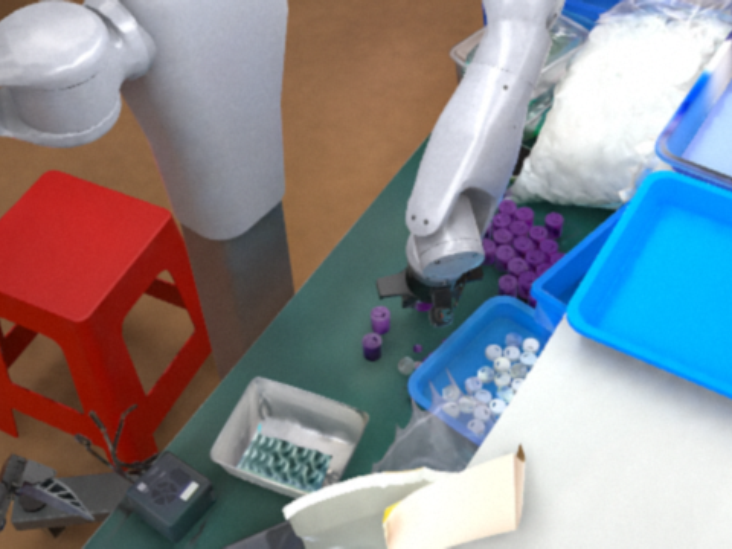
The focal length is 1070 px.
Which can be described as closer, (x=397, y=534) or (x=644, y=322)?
(x=397, y=534)

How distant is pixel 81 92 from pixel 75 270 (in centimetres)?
91.9

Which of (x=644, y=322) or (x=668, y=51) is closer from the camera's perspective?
(x=644, y=322)

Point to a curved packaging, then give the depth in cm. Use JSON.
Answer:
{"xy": [435, 511], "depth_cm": 82.1}

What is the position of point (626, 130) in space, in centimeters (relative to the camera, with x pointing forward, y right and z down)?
(160.1, 38.9, -21.6)

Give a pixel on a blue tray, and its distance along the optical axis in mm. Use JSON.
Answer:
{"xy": [703, 270], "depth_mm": 1002}

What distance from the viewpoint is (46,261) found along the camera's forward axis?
77.58 inches

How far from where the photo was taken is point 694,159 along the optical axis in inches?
43.21

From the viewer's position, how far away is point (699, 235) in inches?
40.56

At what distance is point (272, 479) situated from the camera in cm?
135.5

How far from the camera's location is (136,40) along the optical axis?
1.129m

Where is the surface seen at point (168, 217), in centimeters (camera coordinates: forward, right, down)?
(203.2, -37.4, -10.8)

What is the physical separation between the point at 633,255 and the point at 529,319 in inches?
19.33

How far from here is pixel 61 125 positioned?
1109 mm

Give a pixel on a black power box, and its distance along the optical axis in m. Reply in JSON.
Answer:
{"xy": [168, 490], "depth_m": 1.317}

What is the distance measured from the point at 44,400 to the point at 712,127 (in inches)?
57.98

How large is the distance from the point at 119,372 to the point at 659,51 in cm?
111.5

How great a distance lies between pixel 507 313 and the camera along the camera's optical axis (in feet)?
4.993

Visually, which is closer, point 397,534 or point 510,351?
point 397,534

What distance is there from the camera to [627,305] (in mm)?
979
